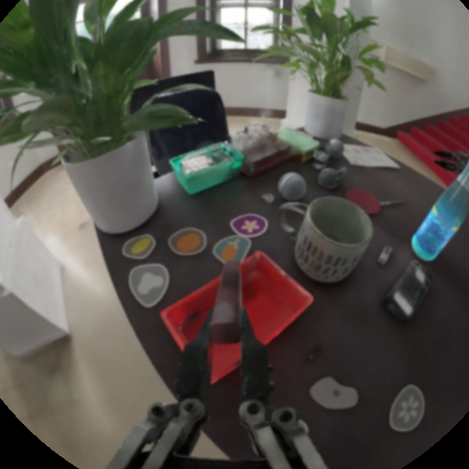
> To center the gripper on the water bottle at <451, 201>, go left or right?
right
> What is the projected distance from the fingertips to the grey green patterned mug at <328, 246> along the approach direction (centimetres)? No need to be exact. Number only.
11
> Compute the x-y correction (tool frame, no approach) needed to point the gripper at the brown flat case at <258, 163>. Report lengths in centimetres. No need to be exact. Number only. Use signs: + is right and up.
5, 1
> How much up-down offset separates the water bottle at <451, 201> from the TCP's approach line in the tool frame (centimetres)? No need to be exact. Number only. Positive means up.
3
> how far ahead of the gripper tips is the sticker at <233, 253> along its axis
Report lengths in centimetres. No need to be exact. Number only.
18
